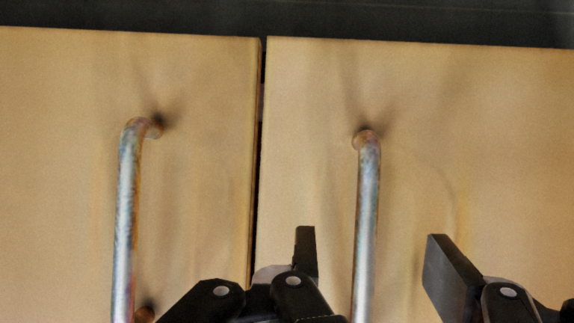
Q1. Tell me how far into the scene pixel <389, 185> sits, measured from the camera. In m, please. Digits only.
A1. 0.225

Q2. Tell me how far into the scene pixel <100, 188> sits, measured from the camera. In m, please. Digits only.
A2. 0.231

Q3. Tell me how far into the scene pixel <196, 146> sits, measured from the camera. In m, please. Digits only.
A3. 0.229

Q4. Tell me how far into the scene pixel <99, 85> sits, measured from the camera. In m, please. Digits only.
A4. 0.230

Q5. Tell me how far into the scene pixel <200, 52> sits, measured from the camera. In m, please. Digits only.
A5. 0.229

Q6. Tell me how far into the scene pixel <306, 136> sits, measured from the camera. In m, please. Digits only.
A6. 0.226

